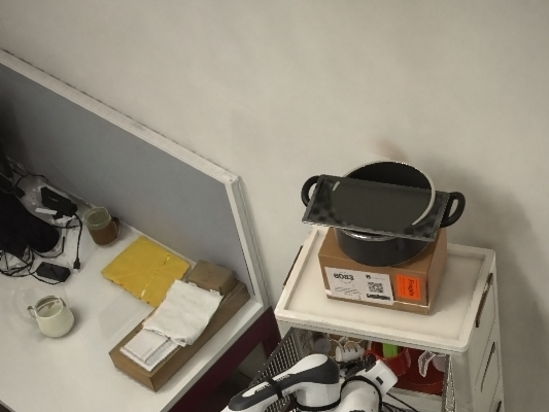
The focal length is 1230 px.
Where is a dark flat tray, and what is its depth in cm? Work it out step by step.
Pixel: (358, 204)
Edges: (311, 198), (441, 217)
Size in the image = √((441 - 311)² + (217 - 198)²) = 131 px
Actual size ≈ 29.9 cm
Depth = focal length × actual size / size in the image = 1230 × 29.9 / 131 = 280.7 cm
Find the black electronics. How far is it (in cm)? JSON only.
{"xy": [14, 217], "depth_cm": 429.5}
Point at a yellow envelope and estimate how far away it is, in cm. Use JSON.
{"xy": [143, 260], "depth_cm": 410.8}
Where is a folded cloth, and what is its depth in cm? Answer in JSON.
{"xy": [192, 305], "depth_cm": 385.9}
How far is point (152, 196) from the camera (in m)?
3.934
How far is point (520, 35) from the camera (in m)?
2.409
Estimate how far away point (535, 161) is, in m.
2.646
